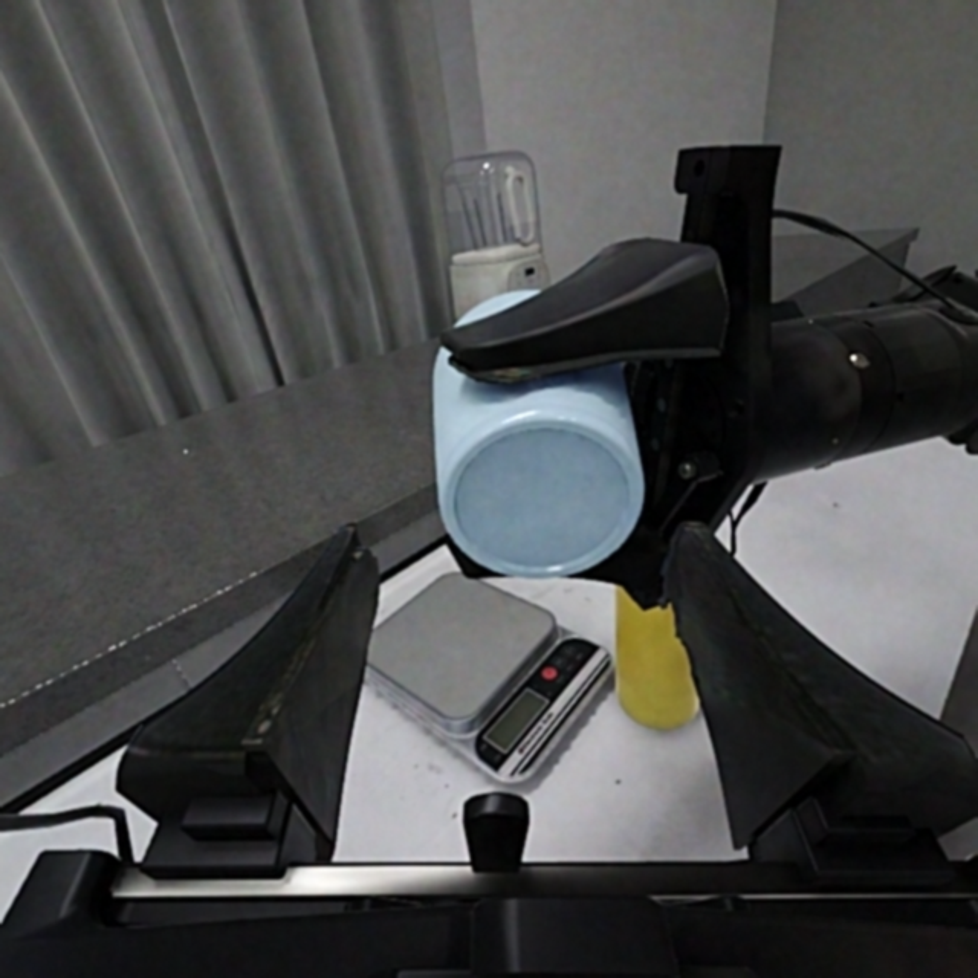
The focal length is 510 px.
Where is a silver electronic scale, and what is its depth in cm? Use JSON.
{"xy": [430, 647], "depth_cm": 45.2}
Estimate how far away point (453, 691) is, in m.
0.41
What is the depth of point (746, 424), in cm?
15.4
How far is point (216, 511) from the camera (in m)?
0.61
